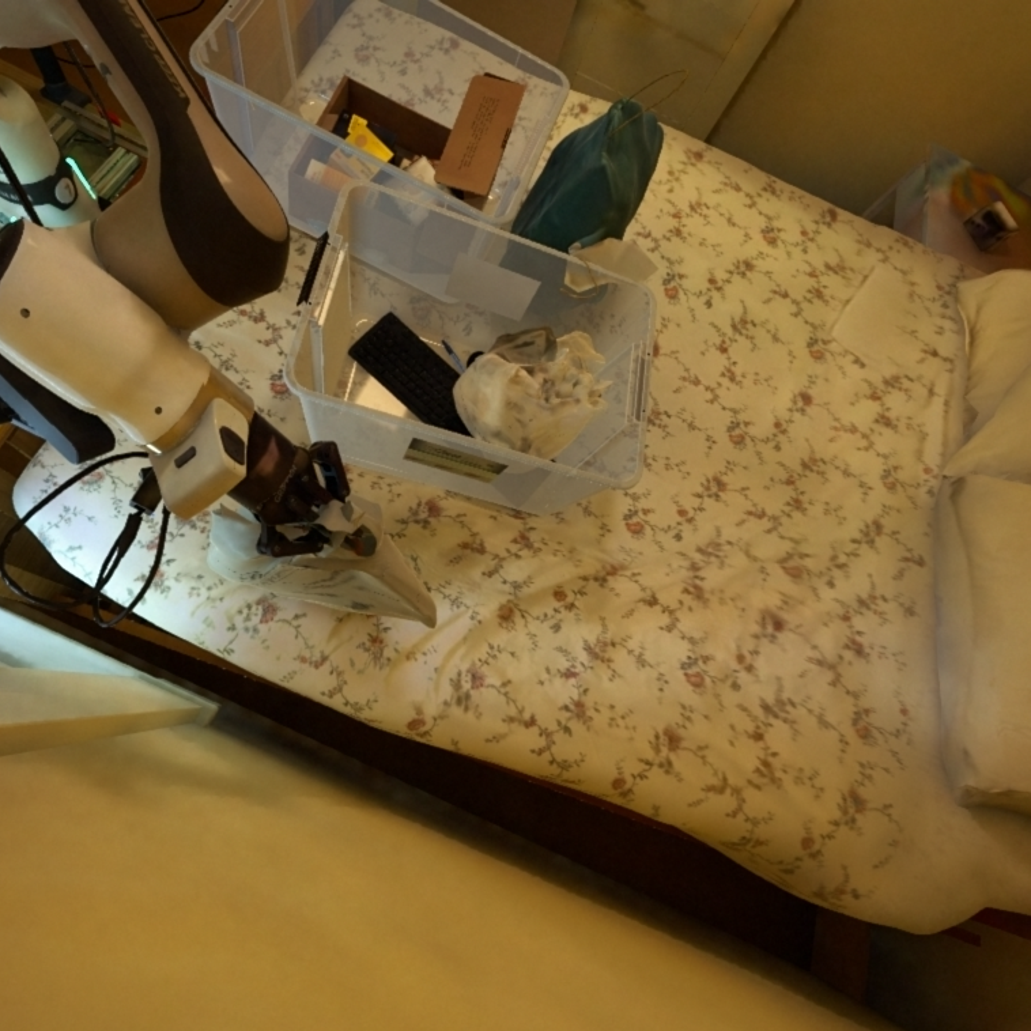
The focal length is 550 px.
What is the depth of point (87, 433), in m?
0.440
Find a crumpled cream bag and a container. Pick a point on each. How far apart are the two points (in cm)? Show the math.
Crumpled cream bag: pixel (537, 377), depth ≈ 89.6 cm
Container: pixel (411, 261), depth ≈ 96.8 cm
Offset in the image plane ≈ 31.1 cm
Depth offset = 96.8 − 89.6 = 7.2 cm
Total distance = √(offset in the image plane² + depth offset²) = √(31.1² + 7.2²) = 31.9 cm
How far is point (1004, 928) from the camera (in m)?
1.125
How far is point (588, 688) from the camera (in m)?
0.925
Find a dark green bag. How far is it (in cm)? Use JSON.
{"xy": [576, 196], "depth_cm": 87.7}
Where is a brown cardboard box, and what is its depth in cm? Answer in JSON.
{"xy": [475, 133], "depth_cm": 95.2}
